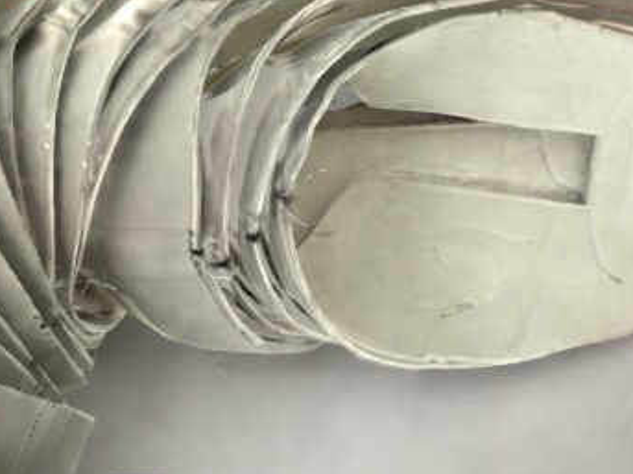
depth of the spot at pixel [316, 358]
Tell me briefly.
Roughly 101.0cm from the viewpoint.
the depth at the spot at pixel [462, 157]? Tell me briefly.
Its depth is about 102.5cm.
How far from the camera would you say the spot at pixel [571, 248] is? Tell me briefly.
101.9cm or so.
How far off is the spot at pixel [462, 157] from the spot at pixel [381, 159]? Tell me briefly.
I'd say 3.6cm.
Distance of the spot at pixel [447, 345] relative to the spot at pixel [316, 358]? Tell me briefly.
6.2cm or so.
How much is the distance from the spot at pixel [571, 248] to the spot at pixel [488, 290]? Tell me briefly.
Straight line: 4.4cm.
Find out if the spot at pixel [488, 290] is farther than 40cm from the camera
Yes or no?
yes
